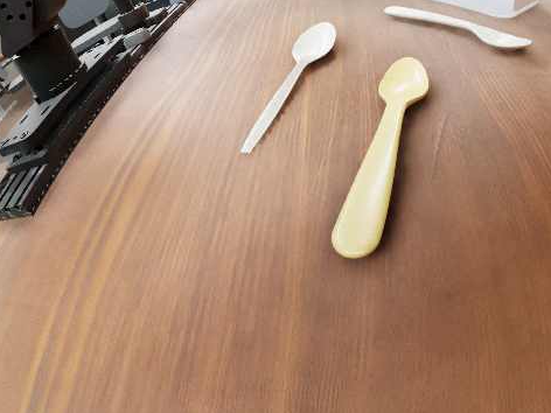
Q: Compared with the white spoon at 309,41, is the yellow spoon at 370,219 farther from the camera? (yes/no)
A: No.
Q: What's the length of the vector from the white spoon at 309,41 to the yellow spoon at 370,219? (in cm) No need to be exact.
A: 21 centimetres.
Q: is the camera less than 20 centimetres away from the spot at 160,349
(yes/no)
A: Yes.
Q: Length of the straight line joining the spot at 483,36 and the spot at 430,401? (in cm) No need to be exact.
A: 28 centimetres.
